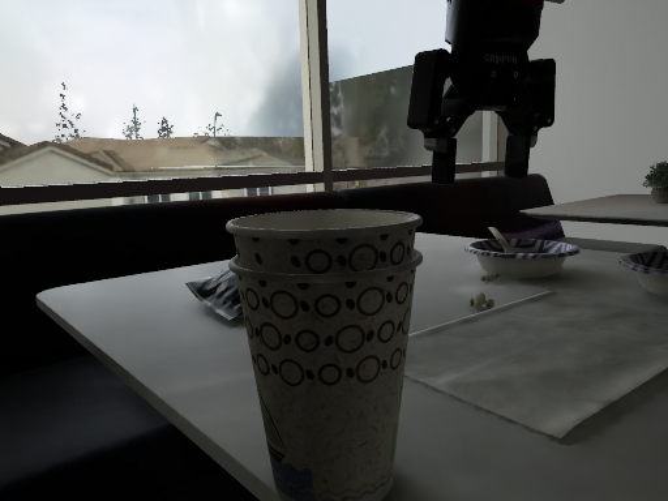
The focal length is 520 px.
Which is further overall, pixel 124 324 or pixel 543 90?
pixel 124 324

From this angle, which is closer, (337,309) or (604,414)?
(337,309)

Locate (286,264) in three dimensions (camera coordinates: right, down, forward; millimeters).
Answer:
(-19, 5, 204)

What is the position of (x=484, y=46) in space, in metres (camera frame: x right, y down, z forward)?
(0.119, -0.161, 0.409)

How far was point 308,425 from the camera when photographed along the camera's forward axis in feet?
0.719

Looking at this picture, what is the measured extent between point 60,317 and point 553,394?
0.502 metres

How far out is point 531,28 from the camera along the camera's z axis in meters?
0.397

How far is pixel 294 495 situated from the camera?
0.768ft

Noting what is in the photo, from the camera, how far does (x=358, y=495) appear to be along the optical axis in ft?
0.755

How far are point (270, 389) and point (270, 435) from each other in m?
0.026

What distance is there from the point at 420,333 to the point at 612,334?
0.165 meters

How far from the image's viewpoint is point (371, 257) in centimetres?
20.6

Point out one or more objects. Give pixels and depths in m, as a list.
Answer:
- white napkin (572,354): 0.405 m
- patterned paper bowl (492,260): 0.683 m
- paper cup (351,324): 0.207 m

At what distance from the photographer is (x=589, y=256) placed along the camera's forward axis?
0.814 meters

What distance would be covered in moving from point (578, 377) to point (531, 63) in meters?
0.267

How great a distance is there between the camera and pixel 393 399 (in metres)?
0.231

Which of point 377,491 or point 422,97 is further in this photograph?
point 422,97

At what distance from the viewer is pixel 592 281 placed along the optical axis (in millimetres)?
651
